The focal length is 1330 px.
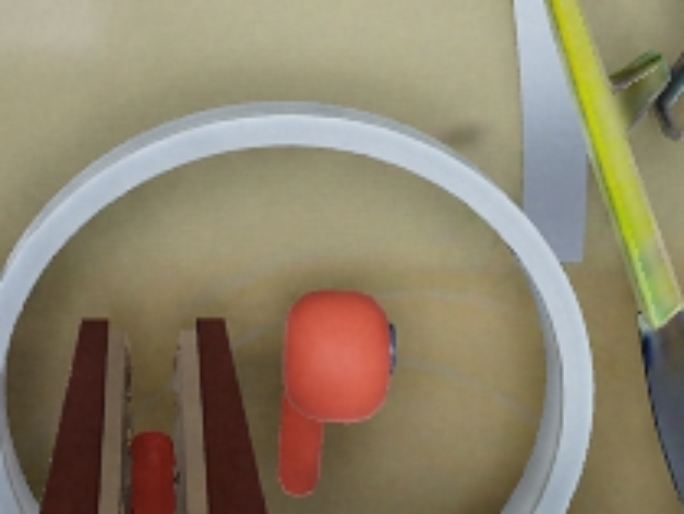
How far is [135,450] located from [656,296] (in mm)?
76

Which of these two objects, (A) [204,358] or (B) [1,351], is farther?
(B) [1,351]

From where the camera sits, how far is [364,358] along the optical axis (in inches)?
6.87

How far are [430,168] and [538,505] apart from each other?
0.05 meters

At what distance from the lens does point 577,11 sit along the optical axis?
0.17 m

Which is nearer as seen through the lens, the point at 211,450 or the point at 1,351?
the point at 211,450

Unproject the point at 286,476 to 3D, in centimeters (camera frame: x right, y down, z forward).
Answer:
(-0.8, 3.1, 19.1)

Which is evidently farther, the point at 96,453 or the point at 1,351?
the point at 1,351

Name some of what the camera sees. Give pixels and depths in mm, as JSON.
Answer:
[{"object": "white tape roll", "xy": [541, 492], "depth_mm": 194}, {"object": "coral earbud", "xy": [335, 335], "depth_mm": 175}]

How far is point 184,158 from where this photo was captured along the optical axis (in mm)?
171

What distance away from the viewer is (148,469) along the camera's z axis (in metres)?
0.16

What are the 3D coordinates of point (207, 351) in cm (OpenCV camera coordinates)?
(-1.6, 1.1, 15.6)

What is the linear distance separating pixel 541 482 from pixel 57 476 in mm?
85

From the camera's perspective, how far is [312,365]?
0.17 m

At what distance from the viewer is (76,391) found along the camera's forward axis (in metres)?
0.15

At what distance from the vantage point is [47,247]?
17.2 centimetres

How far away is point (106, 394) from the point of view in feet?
0.48
